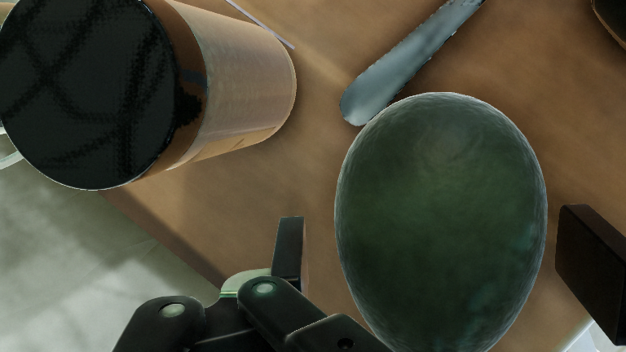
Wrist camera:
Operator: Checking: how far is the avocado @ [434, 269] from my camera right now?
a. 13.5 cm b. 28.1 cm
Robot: a.
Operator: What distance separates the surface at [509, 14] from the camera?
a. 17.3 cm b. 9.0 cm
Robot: a.
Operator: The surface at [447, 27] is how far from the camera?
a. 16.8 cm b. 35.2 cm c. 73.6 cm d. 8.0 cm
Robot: a.
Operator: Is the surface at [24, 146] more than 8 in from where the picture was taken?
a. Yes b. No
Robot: b.
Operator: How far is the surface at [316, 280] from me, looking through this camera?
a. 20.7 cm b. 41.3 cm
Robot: a.
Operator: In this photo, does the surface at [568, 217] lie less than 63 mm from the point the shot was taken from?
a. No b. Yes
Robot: a.
